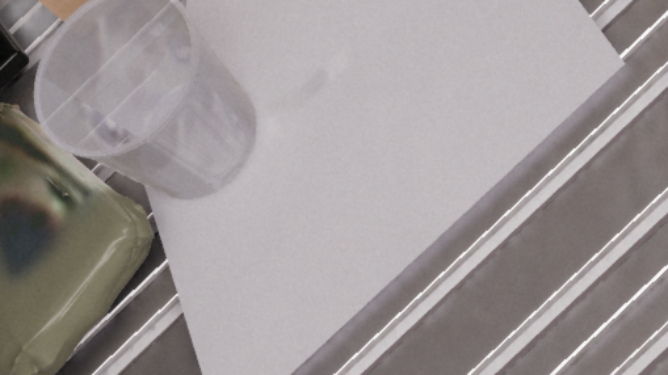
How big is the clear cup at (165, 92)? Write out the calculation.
True span ≈ 9.4 cm
Edge pixels: (48, 42), (255, 132)
Span in pixels = √((255 - 48)² + (132 - 42)²) = 226 px
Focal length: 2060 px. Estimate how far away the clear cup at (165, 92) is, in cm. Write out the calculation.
Depth = focal length × true span / span in pixels = 2060 × 9.4 / 226 = 85.7 cm
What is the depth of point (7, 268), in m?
0.868
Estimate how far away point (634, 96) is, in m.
0.799
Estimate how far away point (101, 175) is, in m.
0.911
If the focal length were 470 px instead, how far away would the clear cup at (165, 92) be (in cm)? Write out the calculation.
Depth = focal length × true span / span in pixels = 470 × 9.4 / 226 = 19.5 cm
